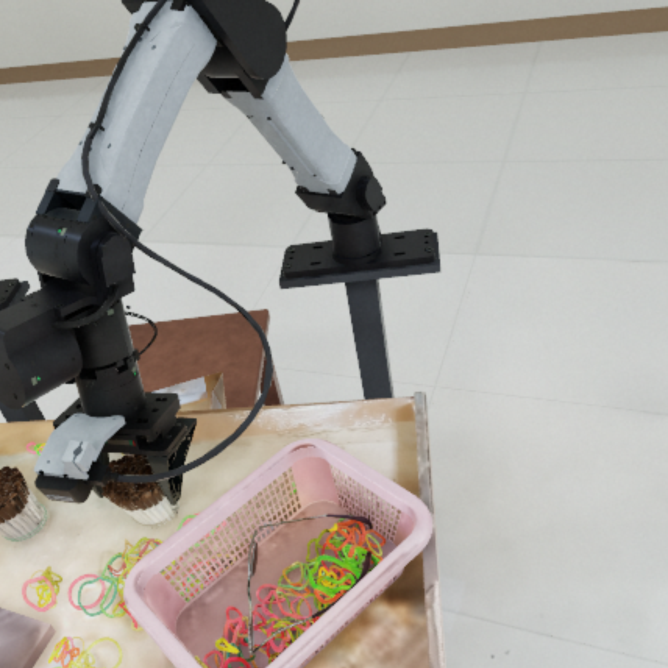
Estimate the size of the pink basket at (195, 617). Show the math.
Real size ≈ 23.1 cm
Opposite edges: (171, 661), (374, 469)
Apparent size = √((374 − 171)² + (661 − 469)²) = 279 px
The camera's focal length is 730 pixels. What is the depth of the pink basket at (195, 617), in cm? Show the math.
Distance = focal length × real size ÷ apparent size = 730 × 23.1 ÷ 279 = 60.4 cm
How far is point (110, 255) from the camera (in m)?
0.568
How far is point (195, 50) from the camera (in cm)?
61.5
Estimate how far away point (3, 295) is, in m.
1.098
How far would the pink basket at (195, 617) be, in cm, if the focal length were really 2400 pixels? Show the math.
Distance = focal length × real size ÷ apparent size = 2400 × 23.1 ÷ 279 = 198.7 cm
